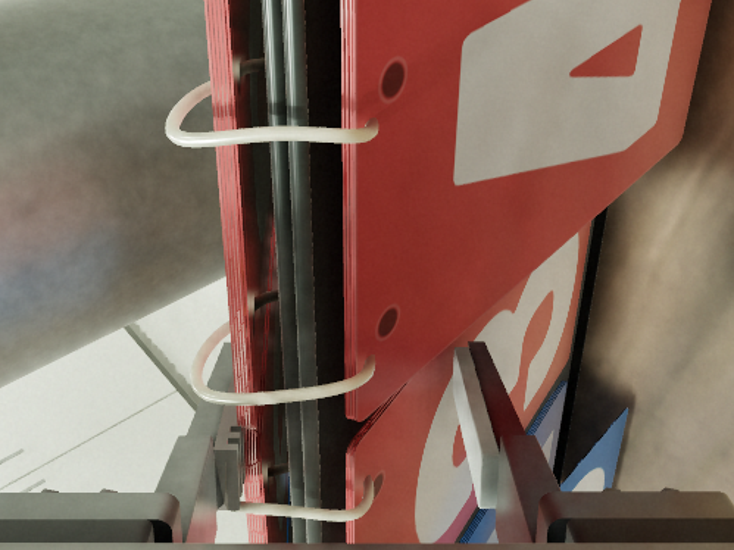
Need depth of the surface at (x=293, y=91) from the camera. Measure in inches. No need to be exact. 5
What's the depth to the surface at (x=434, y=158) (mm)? 156
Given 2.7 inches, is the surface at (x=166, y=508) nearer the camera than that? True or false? false
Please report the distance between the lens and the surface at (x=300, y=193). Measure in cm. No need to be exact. 14
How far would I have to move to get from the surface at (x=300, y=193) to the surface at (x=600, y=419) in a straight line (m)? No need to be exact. 0.22
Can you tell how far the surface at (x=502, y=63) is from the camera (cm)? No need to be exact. 16
